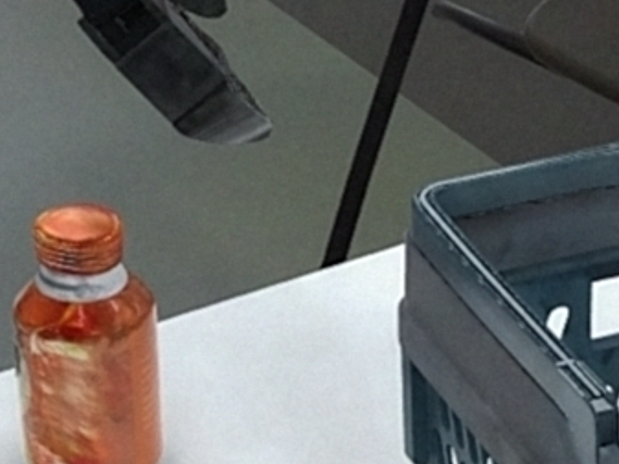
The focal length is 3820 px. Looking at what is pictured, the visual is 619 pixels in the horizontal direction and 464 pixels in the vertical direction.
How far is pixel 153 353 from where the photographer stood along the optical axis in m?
1.713

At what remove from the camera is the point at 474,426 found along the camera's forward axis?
4.666 feet

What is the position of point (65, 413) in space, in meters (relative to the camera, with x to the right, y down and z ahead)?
(-0.109, 0.082, 1.707)

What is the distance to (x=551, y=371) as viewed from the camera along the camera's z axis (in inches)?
53.03

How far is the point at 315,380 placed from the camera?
182.2 cm

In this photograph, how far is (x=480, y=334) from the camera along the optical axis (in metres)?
1.404

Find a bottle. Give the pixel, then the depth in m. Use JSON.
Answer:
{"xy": [101, 387], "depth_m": 1.699}

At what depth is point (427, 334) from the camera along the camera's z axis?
57.38 inches

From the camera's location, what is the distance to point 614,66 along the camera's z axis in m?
3.063

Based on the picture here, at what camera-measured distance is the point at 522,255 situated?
149.2cm
